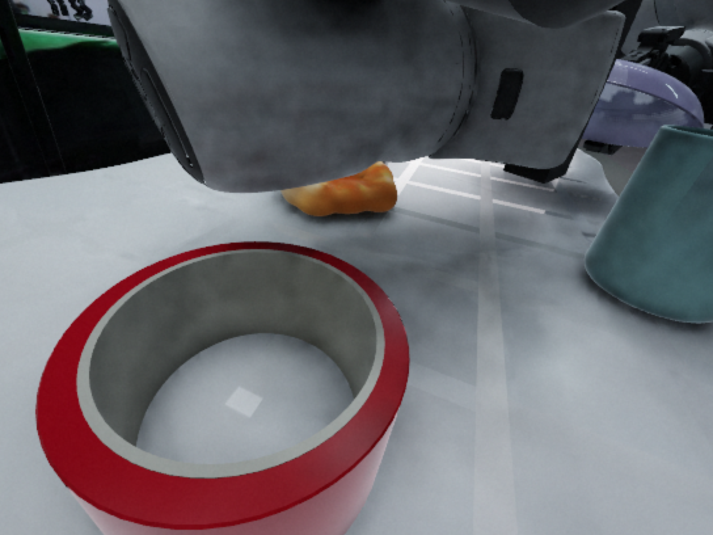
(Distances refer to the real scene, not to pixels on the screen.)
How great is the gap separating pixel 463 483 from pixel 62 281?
20.7 centimetres

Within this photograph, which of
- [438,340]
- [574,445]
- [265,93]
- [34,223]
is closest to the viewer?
[265,93]

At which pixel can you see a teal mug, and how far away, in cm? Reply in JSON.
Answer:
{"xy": [675, 240], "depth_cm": 17.8}

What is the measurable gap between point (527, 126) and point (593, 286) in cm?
13.4

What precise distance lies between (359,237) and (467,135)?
102mm

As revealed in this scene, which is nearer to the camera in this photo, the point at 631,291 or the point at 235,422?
the point at 235,422

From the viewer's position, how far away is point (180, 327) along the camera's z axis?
0.386ft

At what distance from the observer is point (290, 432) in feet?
0.369

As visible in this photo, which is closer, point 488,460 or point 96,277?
point 488,460

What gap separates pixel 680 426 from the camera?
141 mm

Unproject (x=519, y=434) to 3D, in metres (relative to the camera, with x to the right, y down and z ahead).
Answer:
(0.061, 0.062, 0.126)

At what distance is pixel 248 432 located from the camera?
4.34 inches

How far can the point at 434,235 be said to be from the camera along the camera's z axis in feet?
0.845

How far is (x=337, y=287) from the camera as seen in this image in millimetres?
120

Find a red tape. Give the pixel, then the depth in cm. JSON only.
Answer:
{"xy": [161, 335], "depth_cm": 11.0}

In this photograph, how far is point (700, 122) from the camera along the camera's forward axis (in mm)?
280

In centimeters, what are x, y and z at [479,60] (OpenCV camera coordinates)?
(5.8, -9.9, 14.7)

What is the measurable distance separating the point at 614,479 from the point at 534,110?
0.487 ft

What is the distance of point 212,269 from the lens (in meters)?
0.117
